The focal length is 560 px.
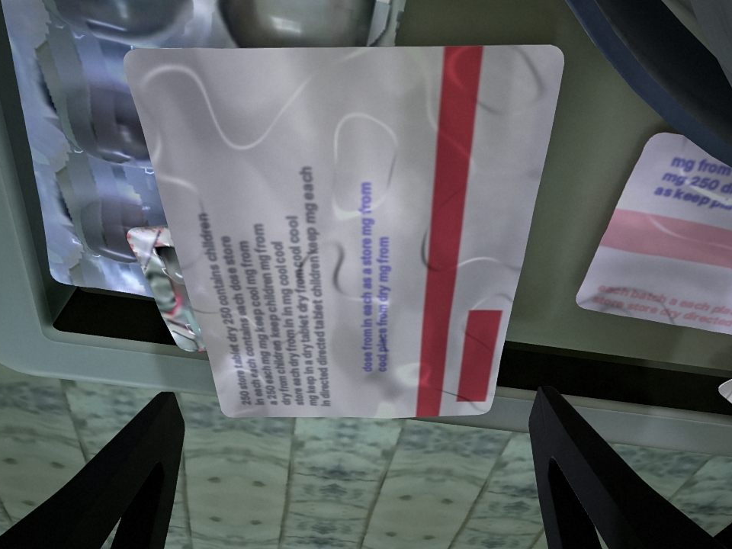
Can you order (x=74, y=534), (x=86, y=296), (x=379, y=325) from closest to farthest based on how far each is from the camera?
(x=74, y=534), (x=379, y=325), (x=86, y=296)

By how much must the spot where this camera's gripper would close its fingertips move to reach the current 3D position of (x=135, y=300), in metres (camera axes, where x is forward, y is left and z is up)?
(0.025, 0.061, 0.023)

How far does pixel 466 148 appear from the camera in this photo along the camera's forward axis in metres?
0.095

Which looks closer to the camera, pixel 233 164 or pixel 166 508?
pixel 233 164

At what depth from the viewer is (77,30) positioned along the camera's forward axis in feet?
0.315

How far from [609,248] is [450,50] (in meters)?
0.059

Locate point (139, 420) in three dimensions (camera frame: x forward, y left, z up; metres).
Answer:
(0.115, 0.046, -0.030)

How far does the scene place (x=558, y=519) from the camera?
0.113 meters

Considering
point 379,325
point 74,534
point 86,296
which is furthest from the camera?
point 86,296

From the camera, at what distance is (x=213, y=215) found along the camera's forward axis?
0.104 m

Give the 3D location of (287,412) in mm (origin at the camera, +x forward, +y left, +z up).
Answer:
(142, 20, -35)

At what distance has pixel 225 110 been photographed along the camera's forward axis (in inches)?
3.62

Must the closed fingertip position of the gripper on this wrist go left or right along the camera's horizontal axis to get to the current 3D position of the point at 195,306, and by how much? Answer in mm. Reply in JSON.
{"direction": "left", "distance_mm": 34}

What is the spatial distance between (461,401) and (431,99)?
78 mm

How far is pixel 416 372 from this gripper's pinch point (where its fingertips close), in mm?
16

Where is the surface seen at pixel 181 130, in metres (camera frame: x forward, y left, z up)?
(0.094, 0.031, 0.024)

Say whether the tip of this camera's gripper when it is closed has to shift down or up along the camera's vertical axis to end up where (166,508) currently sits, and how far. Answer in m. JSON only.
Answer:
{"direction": "down", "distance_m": 0.021}

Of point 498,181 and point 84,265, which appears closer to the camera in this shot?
point 498,181

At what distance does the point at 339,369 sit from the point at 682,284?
0.078 meters

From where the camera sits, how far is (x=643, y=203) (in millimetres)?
113

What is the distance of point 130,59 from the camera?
3.39 inches

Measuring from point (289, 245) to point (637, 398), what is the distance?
115 mm

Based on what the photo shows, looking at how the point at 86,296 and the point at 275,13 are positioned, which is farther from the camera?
the point at 86,296

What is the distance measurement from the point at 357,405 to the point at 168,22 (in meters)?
0.093

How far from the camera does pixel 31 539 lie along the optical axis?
0.084m

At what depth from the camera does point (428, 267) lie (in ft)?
0.366

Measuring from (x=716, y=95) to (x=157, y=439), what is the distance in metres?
0.122
